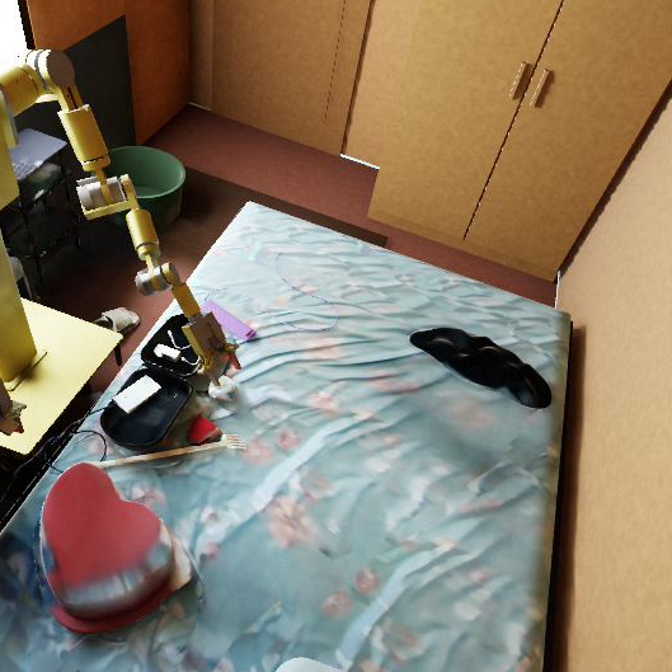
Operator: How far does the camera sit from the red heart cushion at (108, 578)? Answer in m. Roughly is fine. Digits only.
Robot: 1.4
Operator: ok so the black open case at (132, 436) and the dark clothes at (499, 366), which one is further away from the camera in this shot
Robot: dark clothes
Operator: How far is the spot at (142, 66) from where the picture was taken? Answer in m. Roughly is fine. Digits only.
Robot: 3.0
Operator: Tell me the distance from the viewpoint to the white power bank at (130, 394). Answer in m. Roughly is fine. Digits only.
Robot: 1.7
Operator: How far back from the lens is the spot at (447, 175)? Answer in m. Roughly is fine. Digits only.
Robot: 2.9
